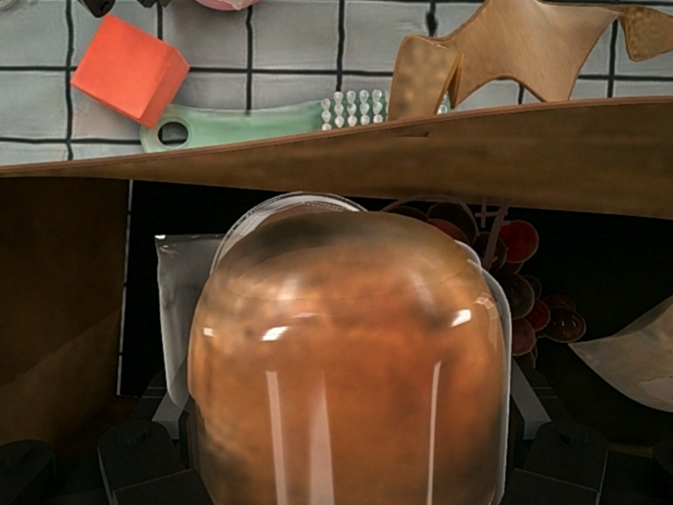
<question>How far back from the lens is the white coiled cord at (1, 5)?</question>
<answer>34.3 cm</answer>
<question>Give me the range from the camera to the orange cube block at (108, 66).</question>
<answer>31.2 cm</answer>
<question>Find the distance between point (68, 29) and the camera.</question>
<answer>34.7 cm</answer>
